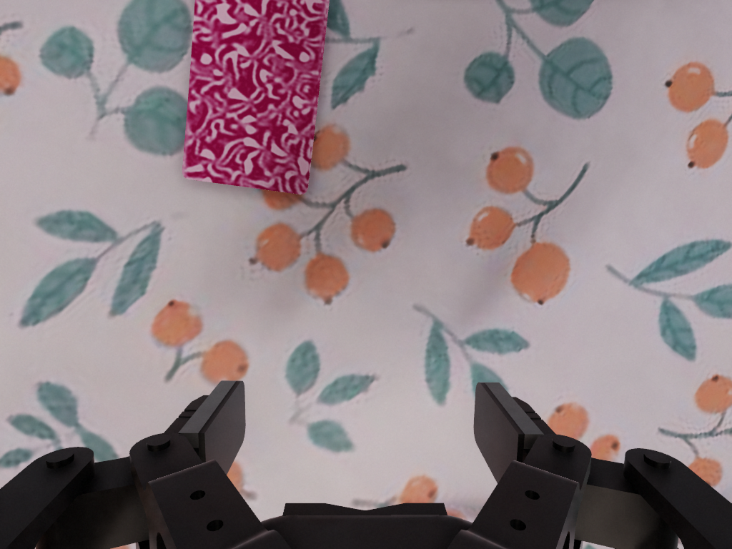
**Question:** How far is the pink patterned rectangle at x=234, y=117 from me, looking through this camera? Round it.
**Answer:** approximately 19 centimeters

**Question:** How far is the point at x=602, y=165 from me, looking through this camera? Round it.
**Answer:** approximately 20 centimeters

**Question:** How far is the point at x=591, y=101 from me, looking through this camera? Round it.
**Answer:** approximately 19 centimeters

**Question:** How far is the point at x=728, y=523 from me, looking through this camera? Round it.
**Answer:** approximately 8 centimeters

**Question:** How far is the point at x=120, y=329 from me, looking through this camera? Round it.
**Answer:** approximately 20 centimeters

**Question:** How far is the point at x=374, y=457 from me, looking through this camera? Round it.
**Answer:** approximately 21 centimeters

